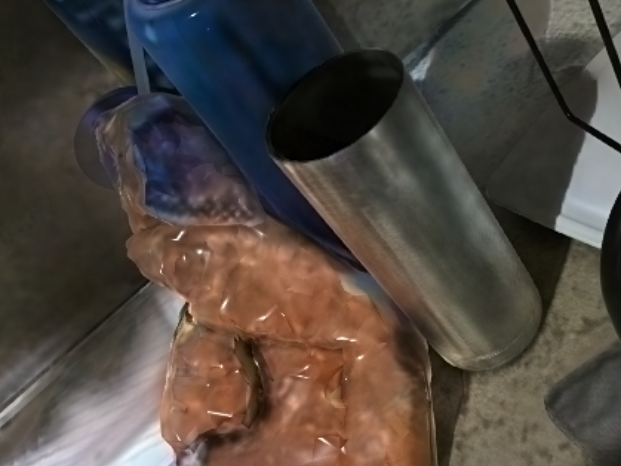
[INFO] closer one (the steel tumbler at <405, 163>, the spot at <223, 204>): The steel tumbler at <405, 163>.
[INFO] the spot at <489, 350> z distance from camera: 20.7 in.
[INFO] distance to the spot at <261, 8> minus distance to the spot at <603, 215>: -2.9 in.
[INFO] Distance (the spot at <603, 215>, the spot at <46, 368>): 18.4 in.
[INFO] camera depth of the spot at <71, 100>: 27.5 in.
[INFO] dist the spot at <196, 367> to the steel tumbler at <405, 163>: 7.6 in.
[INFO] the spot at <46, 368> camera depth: 30.8 in.
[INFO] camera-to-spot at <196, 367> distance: 21.8 in.
